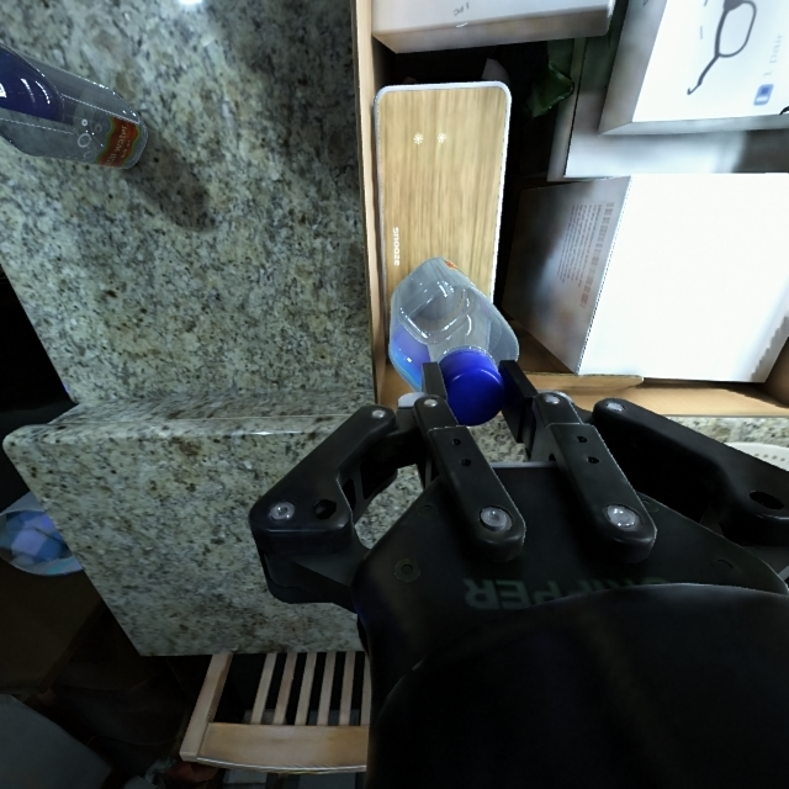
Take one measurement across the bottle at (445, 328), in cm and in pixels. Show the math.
Physical size: about 6.1 cm
Edges: (394, 367), (487, 298)
Size in pixels = sqrt((487 - 394)^2 + (367 - 298)^2) = 116 px
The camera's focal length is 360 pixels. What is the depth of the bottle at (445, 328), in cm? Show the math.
Distance = focal length * physical size / size in pixels = 360 * 6.1 / 116 = 18.9 cm
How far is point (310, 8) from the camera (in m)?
0.351
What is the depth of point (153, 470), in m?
0.469
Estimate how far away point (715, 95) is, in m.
0.203
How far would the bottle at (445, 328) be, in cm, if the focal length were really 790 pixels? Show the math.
Distance = focal length * physical size / size in pixels = 790 * 6.1 / 116 = 41.5 cm
